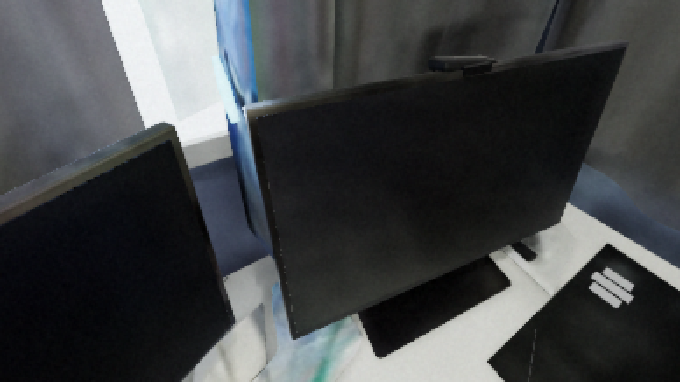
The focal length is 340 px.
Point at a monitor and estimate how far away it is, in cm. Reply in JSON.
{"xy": [342, 183], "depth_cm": 38.2}
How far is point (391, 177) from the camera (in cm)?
41.1
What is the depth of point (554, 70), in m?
0.448
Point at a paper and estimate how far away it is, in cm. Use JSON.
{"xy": [223, 358], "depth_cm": 51.8}
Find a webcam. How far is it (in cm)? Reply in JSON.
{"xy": [465, 65], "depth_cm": 38.5}
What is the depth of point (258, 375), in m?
0.494
